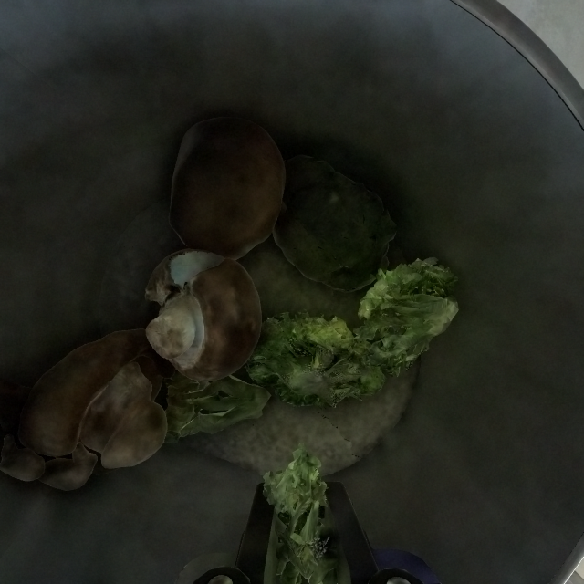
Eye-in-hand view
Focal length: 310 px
sensor-to-brown mushroom at (x=225, y=307) distance ... 113 mm
depth offset the point at (x=552, y=366) relative to the leafy green vegetable at (x=316, y=554) ... 28 mm
range delta the point at (x=319, y=432) minus the point at (x=216, y=308) ... 56 mm
the point at (x=435, y=241) depth (from camera) ... 146 mm
the point at (x=326, y=157) depth from viewpoint ... 147 mm
3D dist the leafy green vegetable at (x=316, y=554) to the brown mushroom at (x=225, y=307) ... 75 mm
